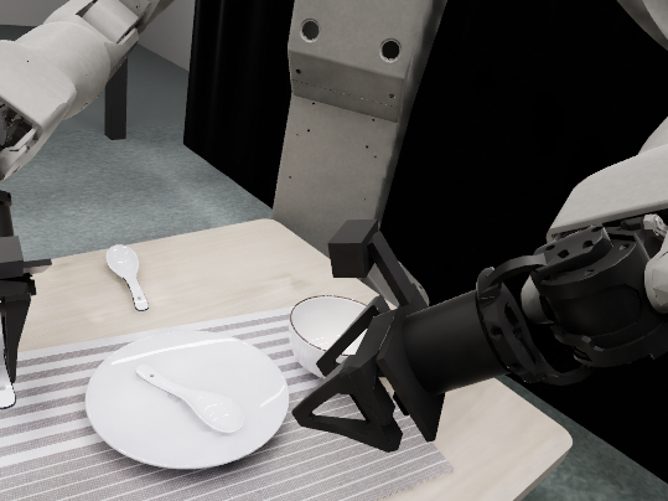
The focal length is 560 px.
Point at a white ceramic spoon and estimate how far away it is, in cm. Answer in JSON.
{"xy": [129, 264], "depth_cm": 78.3}
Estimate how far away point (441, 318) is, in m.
0.361
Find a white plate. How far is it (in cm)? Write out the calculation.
Location: (115, 403)
Edge pixels: (85, 399), (288, 399)
Size in the image = 288 - 85 = 203 px
Physical size: about 20.0 cm
Distance from the camera = focal length * physical size / size in the image = 560 * 20.0 / 203 = 55.2 cm
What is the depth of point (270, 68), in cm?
189.5
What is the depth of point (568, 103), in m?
1.195
